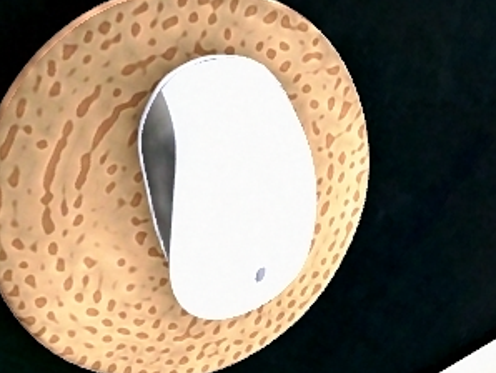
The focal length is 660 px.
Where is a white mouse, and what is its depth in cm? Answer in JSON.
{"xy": [215, 205], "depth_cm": 21.6}
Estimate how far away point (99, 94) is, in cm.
22.0
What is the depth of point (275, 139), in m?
0.221
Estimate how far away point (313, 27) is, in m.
0.251
